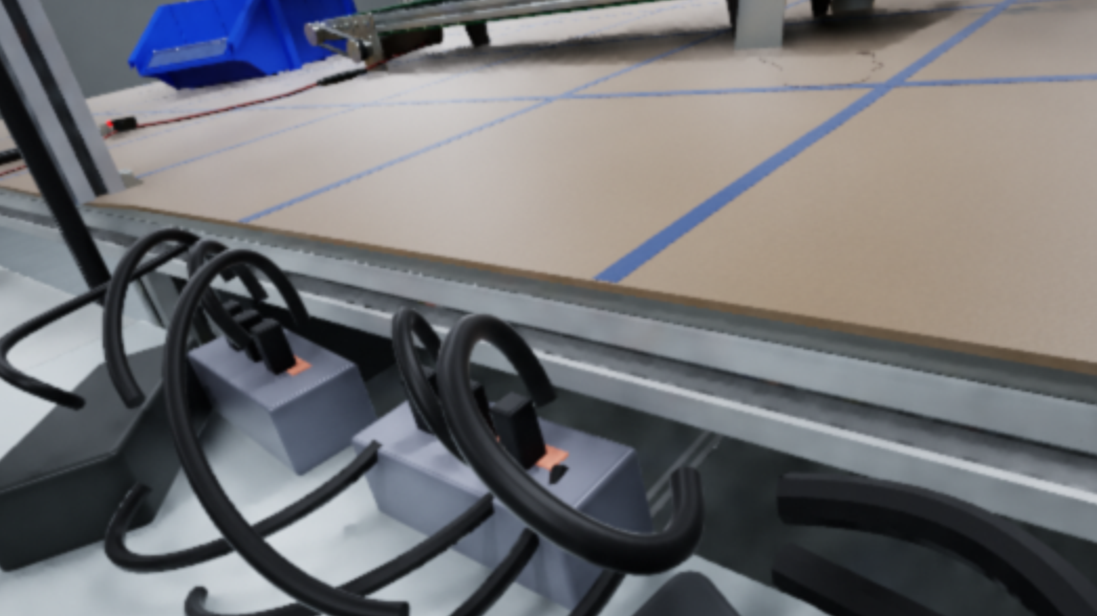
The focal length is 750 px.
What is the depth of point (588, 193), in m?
0.32
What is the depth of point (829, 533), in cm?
100.0
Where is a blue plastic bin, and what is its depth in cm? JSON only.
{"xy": [252, 17], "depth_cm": 113.6}
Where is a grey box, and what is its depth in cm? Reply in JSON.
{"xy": [284, 397], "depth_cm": 29.7}
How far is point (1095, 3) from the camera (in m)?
0.50
